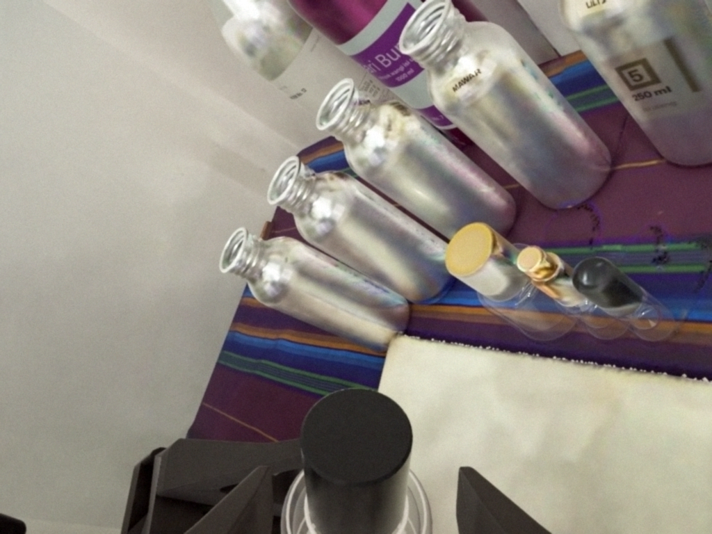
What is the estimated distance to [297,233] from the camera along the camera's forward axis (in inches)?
24.98

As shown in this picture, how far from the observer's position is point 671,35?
8.10 inches

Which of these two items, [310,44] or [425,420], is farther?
[310,44]

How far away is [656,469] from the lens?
0.219 m

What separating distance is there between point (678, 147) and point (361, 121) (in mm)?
173

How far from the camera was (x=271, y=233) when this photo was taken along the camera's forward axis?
69.6 centimetres

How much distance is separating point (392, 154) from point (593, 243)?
0.444 ft

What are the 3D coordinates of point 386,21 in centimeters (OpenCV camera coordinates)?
(2.0, -16.5, 32.6)

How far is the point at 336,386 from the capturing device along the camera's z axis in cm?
43.8

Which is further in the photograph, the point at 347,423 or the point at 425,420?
the point at 425,420

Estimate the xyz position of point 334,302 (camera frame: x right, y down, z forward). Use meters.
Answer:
(-0.016, 0.026, 0.359)

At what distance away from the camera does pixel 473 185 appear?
0.328 metres

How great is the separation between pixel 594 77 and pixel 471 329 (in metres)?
0.204

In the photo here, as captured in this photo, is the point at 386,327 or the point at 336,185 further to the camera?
the point at 386,327

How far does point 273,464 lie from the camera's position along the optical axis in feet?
0.536

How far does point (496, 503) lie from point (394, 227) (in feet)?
0.854

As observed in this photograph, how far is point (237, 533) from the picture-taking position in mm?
84
